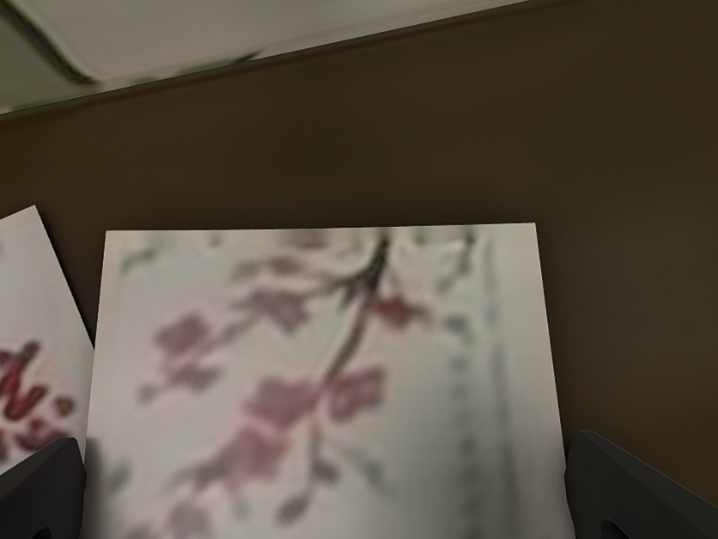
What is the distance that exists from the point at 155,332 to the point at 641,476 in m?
0.088

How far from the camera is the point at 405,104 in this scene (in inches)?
6.33

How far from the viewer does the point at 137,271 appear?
4.65 inches

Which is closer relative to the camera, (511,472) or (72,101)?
(511,472)

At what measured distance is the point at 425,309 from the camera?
12.0 centimetres

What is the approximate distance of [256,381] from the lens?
0.373 feet

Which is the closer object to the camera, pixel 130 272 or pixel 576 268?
pixel 130 272

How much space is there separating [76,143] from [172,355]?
73 millimetres

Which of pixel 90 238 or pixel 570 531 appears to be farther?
pixel 90 238

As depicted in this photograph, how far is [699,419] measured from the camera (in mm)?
143

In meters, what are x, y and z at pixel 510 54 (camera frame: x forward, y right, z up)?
(0.167, 0.043, 0.061)

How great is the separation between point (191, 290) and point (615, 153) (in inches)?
4.64

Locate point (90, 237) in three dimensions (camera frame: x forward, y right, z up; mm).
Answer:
(144, -68, 8)

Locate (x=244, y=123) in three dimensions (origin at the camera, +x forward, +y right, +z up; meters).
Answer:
(0.156, -0.031, 0.040)

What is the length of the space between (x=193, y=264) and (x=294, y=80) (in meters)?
0.068

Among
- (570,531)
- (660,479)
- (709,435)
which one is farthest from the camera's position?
(709,435)

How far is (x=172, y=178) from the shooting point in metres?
0.150

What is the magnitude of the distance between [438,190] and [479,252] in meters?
0.036

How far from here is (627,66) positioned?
0.169 m

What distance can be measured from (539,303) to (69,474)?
9.4 cm

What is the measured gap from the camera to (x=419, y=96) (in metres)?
0.162

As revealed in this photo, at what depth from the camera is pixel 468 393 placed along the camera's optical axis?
11.5cm

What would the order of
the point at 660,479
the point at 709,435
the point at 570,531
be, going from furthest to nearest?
the point at 709,435 → the point at 570,531 → the point at 660,479
